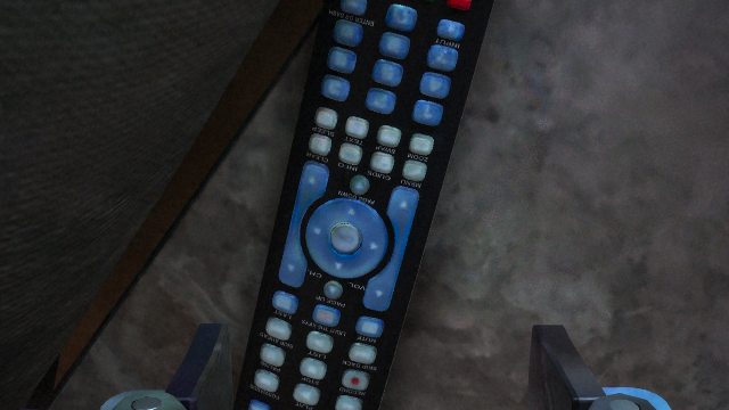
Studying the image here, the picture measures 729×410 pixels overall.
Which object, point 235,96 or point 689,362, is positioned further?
point 235,96

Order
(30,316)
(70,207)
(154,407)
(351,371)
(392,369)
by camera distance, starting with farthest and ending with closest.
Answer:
1. (392,369)
2. (351,371)
3. (30,316)
4. (70,207)
5. (154,407)

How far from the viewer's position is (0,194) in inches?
7.13

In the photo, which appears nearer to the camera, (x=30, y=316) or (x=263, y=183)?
(x=30, y=316)

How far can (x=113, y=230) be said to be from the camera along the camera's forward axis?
0.233m

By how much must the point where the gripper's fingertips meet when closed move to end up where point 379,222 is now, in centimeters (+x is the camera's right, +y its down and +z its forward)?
(0.1, -2.9, 5.2)

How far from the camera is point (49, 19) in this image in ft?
0.528

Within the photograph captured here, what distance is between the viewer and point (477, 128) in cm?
26.1

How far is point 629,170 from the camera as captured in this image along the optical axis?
0.843ft

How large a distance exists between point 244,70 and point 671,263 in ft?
2.081

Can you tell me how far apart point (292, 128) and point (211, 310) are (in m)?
0.074

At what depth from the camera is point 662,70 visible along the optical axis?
0.248 m

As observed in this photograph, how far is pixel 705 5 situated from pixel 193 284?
7.57 inches

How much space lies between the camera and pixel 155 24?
0.583ft

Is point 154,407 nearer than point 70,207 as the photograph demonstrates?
Yes

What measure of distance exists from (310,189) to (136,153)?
0.059 m

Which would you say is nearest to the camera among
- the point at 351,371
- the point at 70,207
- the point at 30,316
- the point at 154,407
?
the point at 154,407

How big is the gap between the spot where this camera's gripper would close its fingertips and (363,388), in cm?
7.3

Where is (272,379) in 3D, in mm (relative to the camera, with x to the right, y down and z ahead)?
(-30, 58, 266)

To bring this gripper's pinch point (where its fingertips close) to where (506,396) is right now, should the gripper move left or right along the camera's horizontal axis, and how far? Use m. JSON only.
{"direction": "right", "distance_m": 0.046}

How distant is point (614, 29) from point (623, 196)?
53 mm

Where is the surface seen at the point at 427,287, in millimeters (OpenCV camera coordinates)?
(22, 28, 277)

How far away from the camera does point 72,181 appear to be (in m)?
0.194

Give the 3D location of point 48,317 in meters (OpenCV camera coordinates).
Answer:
(-0.091, 0.032, 0.234)

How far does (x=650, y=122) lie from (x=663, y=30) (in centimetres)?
2.8

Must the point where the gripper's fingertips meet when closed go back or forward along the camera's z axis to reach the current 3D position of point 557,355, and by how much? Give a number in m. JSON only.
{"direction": "back", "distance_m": 0.028}

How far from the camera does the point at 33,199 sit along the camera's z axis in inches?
7.44
